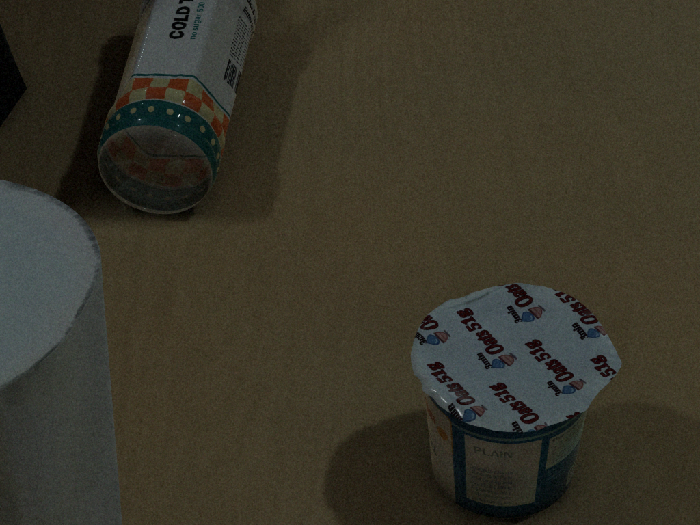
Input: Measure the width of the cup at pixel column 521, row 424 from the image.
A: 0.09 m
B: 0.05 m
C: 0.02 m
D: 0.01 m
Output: A
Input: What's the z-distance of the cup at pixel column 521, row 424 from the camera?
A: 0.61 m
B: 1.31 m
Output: B
